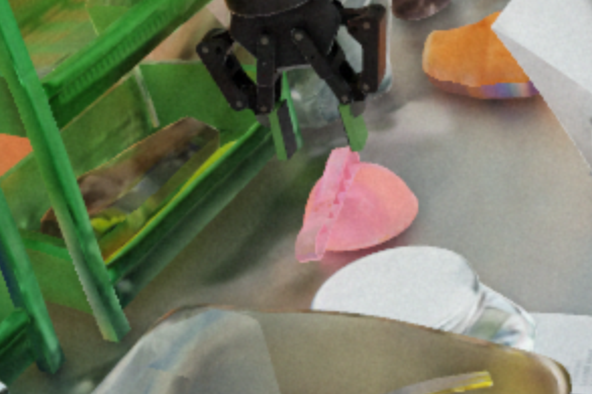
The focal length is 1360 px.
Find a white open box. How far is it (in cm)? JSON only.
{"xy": [546, 33], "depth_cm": 101.1}
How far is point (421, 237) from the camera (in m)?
1.039
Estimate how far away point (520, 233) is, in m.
1.009
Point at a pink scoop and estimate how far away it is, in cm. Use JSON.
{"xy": [332, 215], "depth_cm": 100.8}
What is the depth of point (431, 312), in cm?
88.6
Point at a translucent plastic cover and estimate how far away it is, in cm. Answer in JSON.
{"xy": [203, 390], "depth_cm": 82.3}
